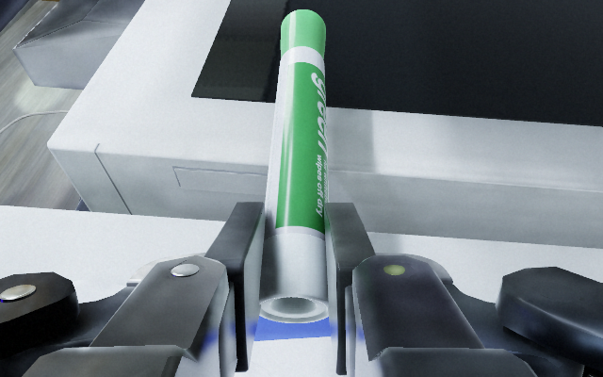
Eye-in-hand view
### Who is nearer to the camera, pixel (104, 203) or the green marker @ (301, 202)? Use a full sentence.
Measured from the camera, the closer of pixel (104, 203) and the green marker @ (301, 202) is the green marker @ (301, 202).

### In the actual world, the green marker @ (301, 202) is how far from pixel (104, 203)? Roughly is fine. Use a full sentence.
The segment joining the green marker @ (301, 202) and pixel (104, 203) has a length of 14 cm.

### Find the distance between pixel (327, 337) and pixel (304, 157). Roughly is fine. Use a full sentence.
The real-world distance between pixel (327, 337) and pixel (304, 157) is approximately 6 cm.

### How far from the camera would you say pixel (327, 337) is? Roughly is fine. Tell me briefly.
The camera sees pixel (327, 337) at a depth of 13 cm.

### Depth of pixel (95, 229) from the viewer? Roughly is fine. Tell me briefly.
The camera sees pixel (95, 229) at a depth of 16 cm.

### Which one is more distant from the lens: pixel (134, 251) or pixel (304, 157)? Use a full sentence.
Comparing how far pixel (134, 251) and pixel (304, 157) are from the camera, the farther is pixel (134, 251).

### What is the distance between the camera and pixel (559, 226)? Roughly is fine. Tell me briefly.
The distance from the camera to pixel (559, 226) is 17 cm.

